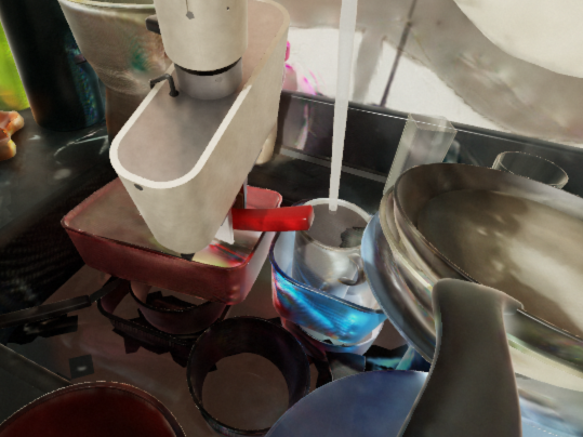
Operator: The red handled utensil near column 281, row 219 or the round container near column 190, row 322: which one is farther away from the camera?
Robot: The round container
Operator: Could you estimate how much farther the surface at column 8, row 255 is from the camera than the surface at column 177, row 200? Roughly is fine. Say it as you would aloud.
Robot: Seventeen centimetres
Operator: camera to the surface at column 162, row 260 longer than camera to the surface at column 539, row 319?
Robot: Yep
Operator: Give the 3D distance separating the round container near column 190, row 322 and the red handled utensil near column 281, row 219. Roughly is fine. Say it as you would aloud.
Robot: Seventeen centimetres
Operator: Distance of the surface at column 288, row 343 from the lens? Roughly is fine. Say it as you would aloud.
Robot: Thirty-seven centimetres
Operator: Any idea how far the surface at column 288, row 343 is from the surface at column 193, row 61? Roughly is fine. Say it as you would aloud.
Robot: Twenty-nine centimetres
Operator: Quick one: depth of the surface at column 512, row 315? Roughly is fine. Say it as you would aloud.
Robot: Twenty centimetres
